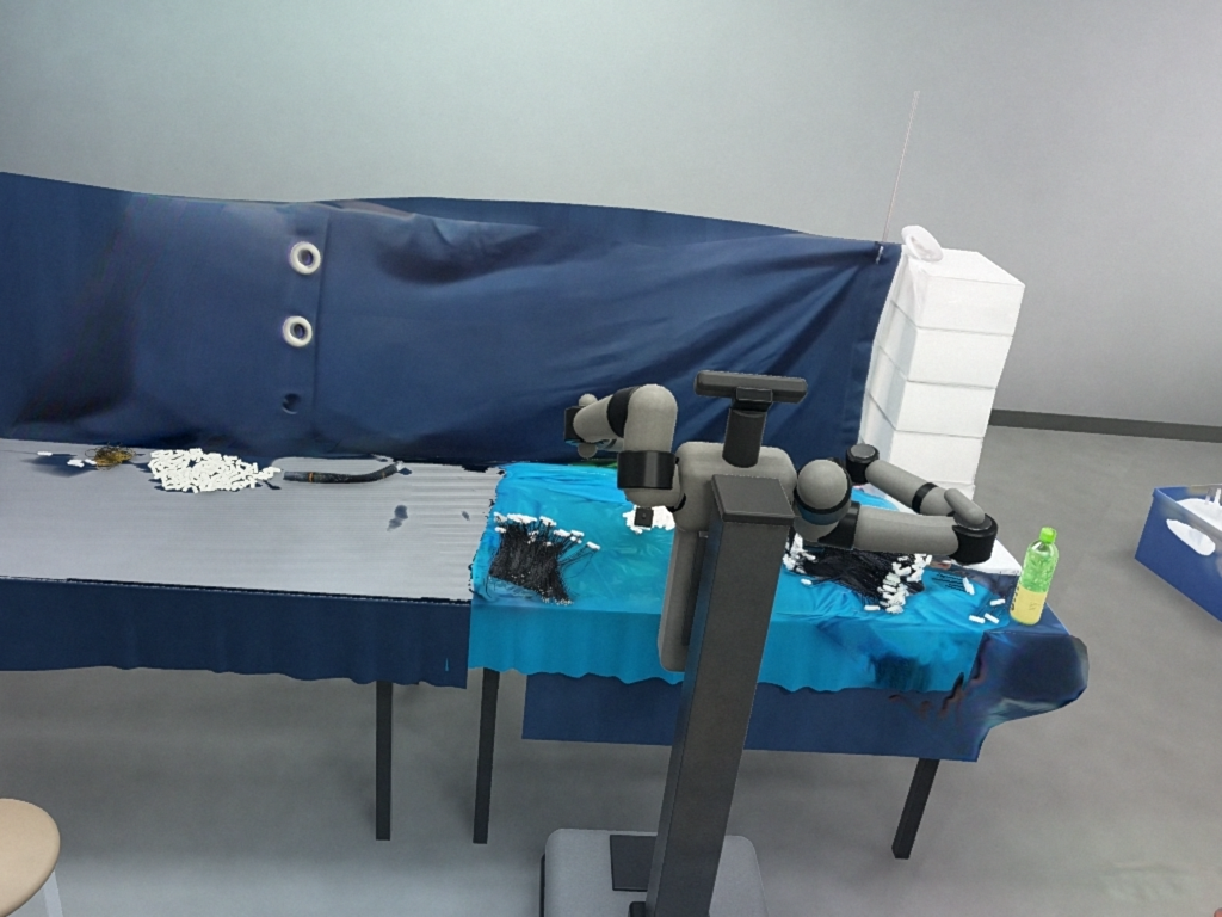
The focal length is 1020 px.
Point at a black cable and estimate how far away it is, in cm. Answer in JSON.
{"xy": [333, 479], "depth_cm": 245.8}
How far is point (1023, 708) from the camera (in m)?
2.274
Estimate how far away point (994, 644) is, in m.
2.205
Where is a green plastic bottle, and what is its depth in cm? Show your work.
Position in the image: (1036, 552)
Endpoints: (1022, 623), (1046, 541)
Size in pixels = √((1046 − 1022)² + (623 − 541)²) = 85 px
Physical size ≈ 19.2 cm
Distance = focal length × physical size / size in pixels = 1020 × 19.2 / 85 = 230.4 cm
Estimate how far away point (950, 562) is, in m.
2.400
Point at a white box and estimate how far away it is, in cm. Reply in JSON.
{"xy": [961, 302], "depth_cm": 236.1}
